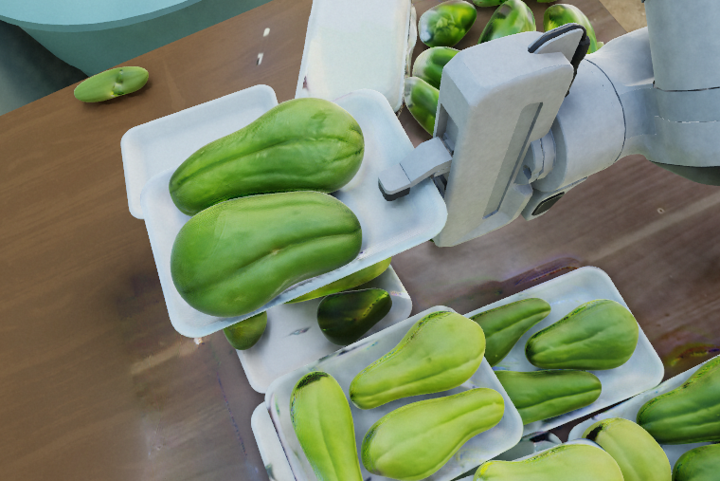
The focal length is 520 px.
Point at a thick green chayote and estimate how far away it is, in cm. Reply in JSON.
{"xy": [241, 259], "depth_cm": 32.2}
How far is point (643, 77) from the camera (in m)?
0.357
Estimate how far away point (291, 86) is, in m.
0.748
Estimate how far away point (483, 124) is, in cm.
31.2
